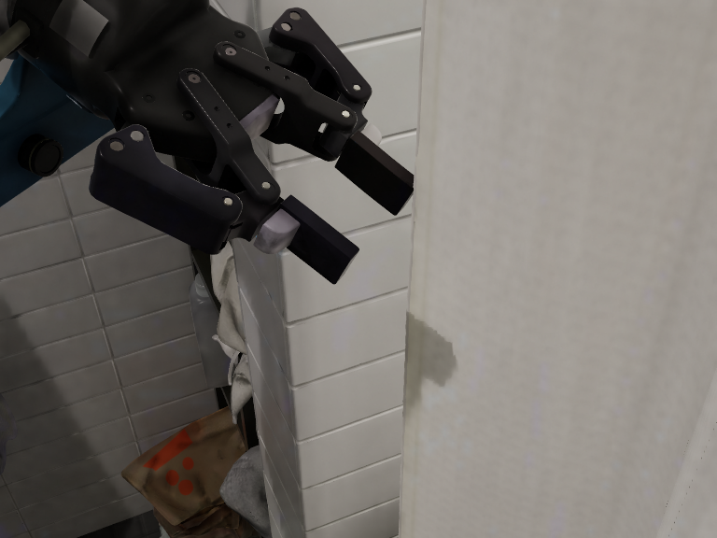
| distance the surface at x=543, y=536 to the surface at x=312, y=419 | 32.0 cm |
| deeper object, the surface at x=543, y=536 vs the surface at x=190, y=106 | the surface at x=543, y=536 |
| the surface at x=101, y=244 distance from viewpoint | 129.6 cm |
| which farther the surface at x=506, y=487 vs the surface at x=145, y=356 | the surface at x=145, y=356 |
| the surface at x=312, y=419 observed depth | 76.6 cm |
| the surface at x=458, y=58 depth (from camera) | 33.3 cm |
